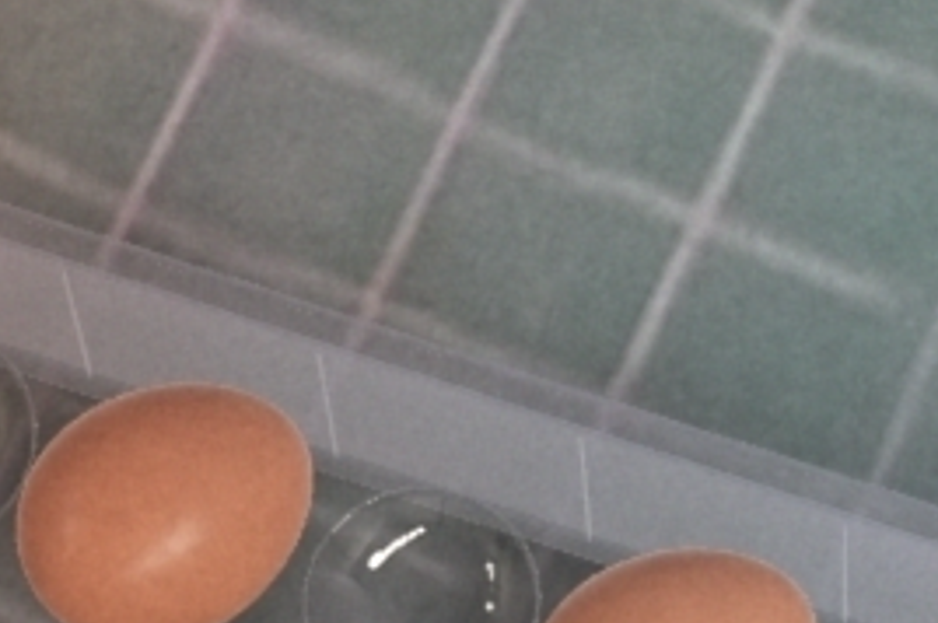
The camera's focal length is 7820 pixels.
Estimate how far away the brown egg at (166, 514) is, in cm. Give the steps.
Physical size ≈ 5.1 cm
Endpoints: (17, 514), (308, 514)
Size in the image = 308 − 17 = 291 px
Distance = focal length × physical size ÷ size in the image = 7820 × 5.1 ÷ 291 = 137.1 cm
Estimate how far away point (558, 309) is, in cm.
141.0
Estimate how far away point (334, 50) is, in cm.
142.3
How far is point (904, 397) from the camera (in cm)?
140.4
